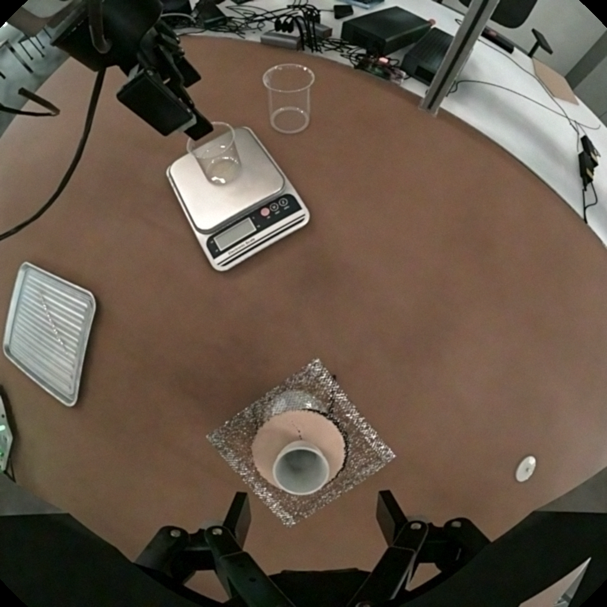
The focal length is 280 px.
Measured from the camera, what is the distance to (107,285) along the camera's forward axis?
0.368 metres

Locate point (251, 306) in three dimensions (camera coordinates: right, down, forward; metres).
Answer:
(-0.069, 0.004, 0.368)

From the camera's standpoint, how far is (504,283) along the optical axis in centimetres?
38.2

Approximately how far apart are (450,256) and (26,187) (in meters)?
0.895

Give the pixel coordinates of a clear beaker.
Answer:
(216, 162)

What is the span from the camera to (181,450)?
0.340 metres

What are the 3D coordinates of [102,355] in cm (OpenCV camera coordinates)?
(-31.0, 8.0, 35.4)

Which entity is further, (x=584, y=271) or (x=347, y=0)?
(x=347, y=0)

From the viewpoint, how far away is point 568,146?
1.457 feet

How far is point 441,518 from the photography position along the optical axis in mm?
330

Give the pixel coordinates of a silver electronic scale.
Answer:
(228, 225)

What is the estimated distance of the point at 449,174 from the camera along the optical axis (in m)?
0.404

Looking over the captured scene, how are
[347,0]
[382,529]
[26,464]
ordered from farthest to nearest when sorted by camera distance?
1. [347,0]
2. [26,464]
3. [382,529]

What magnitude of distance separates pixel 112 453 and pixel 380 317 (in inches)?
18.28

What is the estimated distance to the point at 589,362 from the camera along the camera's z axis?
1.205 ft

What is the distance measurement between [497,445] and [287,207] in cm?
49.7

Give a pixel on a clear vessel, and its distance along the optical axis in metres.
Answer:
(288, 117), 0.365 metres

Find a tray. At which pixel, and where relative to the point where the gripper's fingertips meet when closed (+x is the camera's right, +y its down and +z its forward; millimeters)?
[31, 341], offset (-512, -51, 202)

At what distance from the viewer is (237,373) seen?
35.7 cm

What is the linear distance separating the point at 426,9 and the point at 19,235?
1338mm

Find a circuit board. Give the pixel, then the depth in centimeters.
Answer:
(394, 77), 42.2 centimeters
